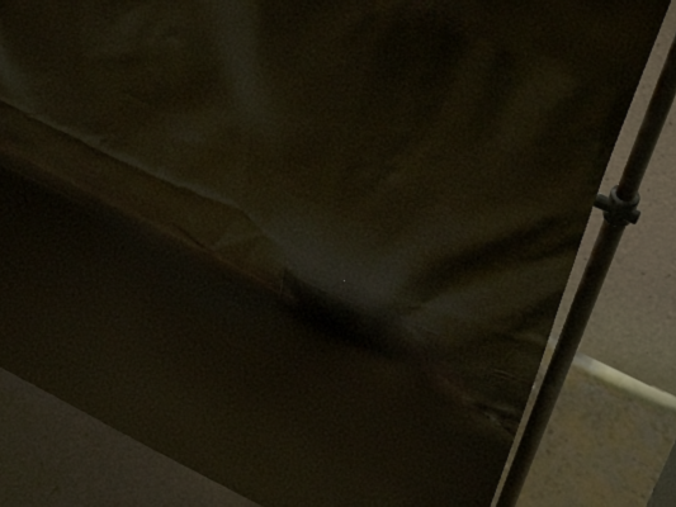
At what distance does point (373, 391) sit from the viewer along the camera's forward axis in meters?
1.78

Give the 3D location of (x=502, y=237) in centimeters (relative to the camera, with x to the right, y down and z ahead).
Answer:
(16.1, -1.5, 152.6)

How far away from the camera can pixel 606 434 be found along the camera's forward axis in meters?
2.69

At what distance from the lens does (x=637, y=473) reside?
2.65m

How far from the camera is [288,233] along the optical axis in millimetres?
1660

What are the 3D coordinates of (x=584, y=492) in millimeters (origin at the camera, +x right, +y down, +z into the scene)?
(411, 399, 2613)

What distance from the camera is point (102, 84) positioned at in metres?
1.66

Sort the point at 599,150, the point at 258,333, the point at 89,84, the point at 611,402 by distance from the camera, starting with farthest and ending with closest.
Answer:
the point at 611,402, the point at 258,333, the point at 89,84, the point at 599,150

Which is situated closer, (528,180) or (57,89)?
(528,180)

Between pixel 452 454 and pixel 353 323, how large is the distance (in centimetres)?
23.1

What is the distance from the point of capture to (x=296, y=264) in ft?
5.50

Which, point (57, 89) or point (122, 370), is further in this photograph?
point (122, 370)

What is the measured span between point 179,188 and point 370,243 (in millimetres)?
239

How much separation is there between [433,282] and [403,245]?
0.05m

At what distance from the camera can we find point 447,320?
5.376ft

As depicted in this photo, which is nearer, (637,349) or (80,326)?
(80,326)

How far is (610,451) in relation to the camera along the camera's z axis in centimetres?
266.9

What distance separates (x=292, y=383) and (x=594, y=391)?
103.5cm

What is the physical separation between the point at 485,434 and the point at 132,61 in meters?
0.57

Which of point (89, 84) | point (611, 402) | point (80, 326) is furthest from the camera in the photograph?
point (611, 402)

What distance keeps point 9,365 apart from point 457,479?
0.71m

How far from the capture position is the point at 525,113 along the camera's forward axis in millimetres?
1399

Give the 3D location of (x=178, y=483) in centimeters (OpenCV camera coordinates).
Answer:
(-26.1, 37.6, 256.1)
